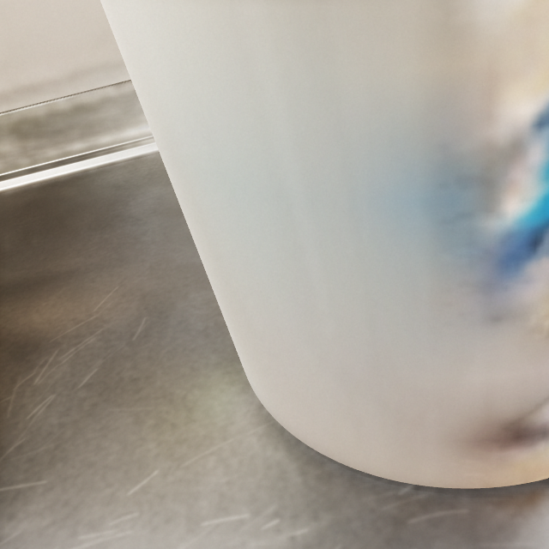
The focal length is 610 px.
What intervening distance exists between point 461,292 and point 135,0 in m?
0.109

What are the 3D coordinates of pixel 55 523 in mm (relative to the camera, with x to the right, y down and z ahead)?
(-88, 100, 244)

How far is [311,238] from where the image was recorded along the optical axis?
0.530 feet

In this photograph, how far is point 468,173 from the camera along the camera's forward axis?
0.446ft

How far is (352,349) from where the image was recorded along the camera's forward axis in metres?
0.185

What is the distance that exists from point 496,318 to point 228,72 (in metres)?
0.094

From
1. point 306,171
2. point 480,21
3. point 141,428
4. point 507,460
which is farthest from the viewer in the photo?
point 141,428

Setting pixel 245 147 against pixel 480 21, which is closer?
pixel 480 21

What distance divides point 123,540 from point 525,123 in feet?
0.662

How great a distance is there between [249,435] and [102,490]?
6.4cm

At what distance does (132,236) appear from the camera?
0.408 meters

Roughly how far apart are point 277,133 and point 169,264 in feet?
0.786

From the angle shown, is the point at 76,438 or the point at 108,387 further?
the point at 108,387

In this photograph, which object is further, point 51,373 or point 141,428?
point 51,373

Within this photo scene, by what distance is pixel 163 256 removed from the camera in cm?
38.1

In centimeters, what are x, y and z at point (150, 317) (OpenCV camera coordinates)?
(-6.8, 2.4, 33.6)

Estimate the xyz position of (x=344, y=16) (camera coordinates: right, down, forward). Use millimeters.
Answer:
(14, -50, 119)

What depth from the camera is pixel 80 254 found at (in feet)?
1.321

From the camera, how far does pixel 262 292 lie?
193 millimetres

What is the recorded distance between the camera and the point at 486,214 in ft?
0.467

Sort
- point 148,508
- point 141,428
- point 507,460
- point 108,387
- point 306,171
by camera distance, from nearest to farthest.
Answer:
point 306,171 → point 507,460 → point 148,508 → point 141,428 → point 108,387

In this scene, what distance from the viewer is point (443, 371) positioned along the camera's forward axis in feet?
0.589
